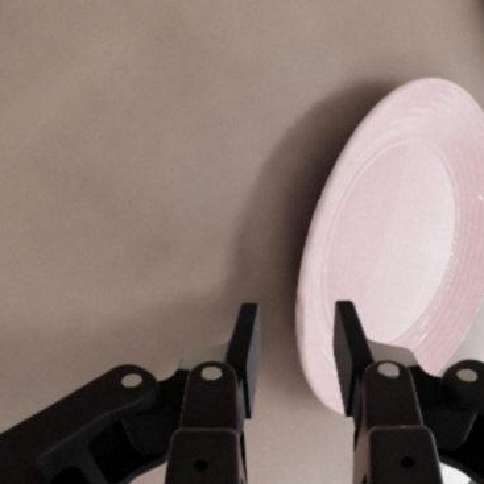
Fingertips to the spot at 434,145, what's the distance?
14.5 cm.
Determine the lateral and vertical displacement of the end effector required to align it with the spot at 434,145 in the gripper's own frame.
Right: 8.9 cm / up: 6.4 cm.
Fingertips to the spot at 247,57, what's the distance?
10.4 cm.
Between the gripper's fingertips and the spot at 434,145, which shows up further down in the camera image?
The gripper's fingertips.
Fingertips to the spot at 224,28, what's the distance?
11.5 cm.
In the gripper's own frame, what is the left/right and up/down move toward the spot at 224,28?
Left: 2.8 cm / up: 11.0 cm.
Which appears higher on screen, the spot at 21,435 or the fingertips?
The fingertips.
